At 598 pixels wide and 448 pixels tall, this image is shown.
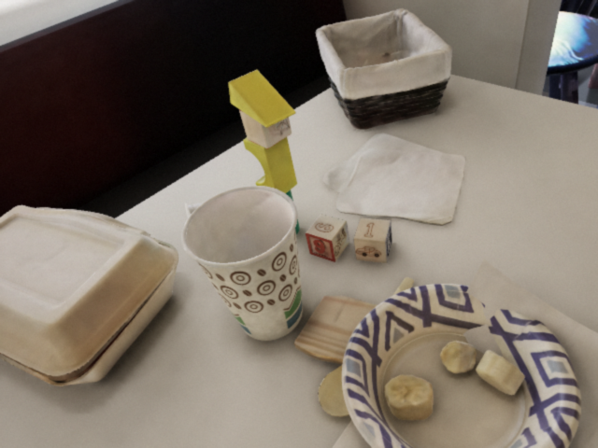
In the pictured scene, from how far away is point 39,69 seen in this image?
3.028 ft

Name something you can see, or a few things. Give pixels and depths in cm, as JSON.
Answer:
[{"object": "letter block", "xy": [335, 238], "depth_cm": 44.3}, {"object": "takeout container", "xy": [73, 282], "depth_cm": 39.0}, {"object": "white napkin", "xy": [381, 140], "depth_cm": 59.7}, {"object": "basket", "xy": [404, 71], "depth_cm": 56.9}, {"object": "white napkins", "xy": [384, 173], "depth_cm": 54.5}, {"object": "patterned paper cup", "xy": [251, 226], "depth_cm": 40.1}]

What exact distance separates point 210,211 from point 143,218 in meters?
0.221

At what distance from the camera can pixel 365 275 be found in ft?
1.438

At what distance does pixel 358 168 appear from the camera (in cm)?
55.9

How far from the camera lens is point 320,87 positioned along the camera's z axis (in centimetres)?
129.7

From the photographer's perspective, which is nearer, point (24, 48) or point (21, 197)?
point (24, 48)

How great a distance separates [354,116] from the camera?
611mm

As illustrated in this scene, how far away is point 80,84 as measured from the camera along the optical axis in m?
0.977

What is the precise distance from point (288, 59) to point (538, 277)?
3.340 ft

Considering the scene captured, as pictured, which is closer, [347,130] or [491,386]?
[491,386]

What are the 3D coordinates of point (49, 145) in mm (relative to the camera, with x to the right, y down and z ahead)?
(-525, -166, 979)

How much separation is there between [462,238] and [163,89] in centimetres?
86.0

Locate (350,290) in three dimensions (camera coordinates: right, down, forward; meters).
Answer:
(0.048, 0.062, 0.428)

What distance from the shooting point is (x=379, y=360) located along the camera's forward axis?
355mm

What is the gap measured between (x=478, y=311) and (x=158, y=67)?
945mm

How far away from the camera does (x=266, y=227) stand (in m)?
0.400

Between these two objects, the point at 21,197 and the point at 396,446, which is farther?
the point at 21,197
